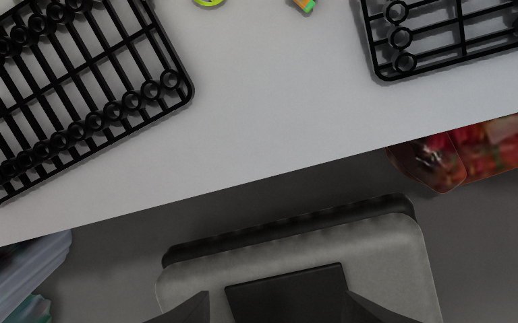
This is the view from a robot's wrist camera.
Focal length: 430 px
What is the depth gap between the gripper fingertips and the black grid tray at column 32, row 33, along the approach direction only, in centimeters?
15.1cm

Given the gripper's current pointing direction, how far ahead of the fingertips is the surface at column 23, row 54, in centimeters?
15.9cm

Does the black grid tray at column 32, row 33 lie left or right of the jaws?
left

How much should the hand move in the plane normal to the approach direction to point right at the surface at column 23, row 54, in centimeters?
left: 16.6cm; up: 8.8cm

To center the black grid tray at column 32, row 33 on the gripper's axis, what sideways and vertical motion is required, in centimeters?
left: 15.3cm; up: 10.1cm

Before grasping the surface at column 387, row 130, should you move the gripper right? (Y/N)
Y

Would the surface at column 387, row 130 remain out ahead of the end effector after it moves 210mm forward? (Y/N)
N

